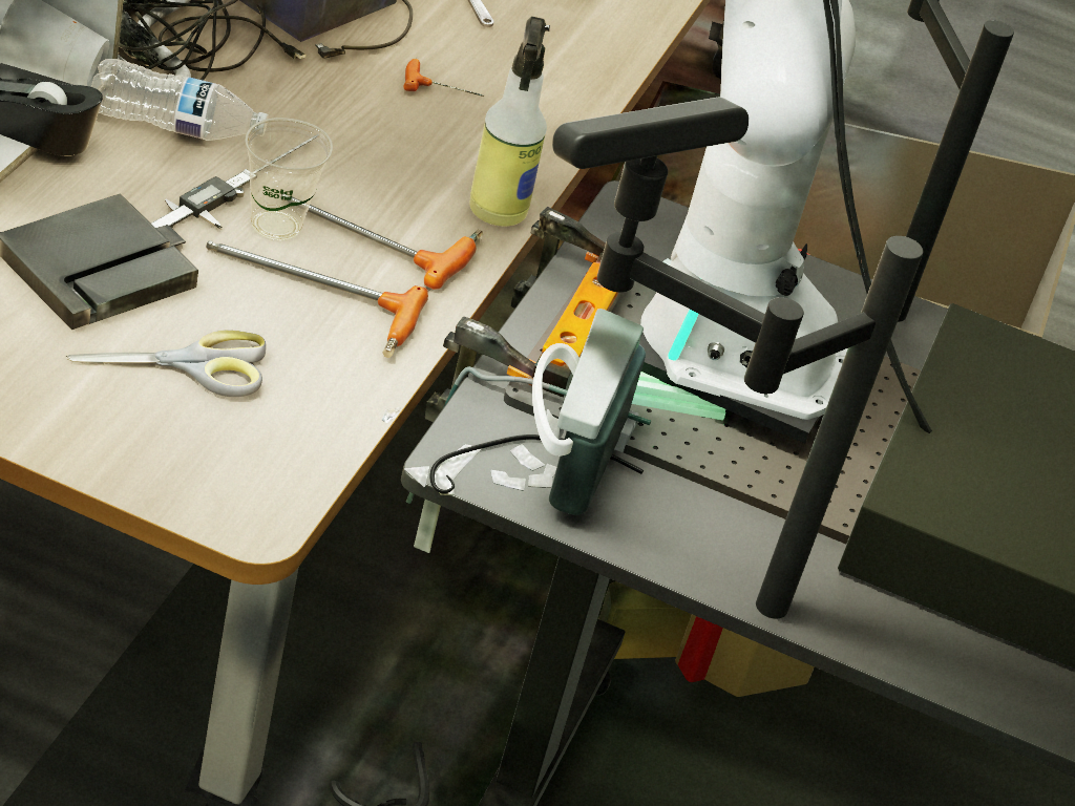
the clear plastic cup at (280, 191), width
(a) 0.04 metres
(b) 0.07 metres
b
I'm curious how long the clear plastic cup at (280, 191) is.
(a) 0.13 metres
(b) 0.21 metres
a
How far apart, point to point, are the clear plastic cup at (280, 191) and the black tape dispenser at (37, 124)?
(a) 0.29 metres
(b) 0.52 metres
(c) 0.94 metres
a
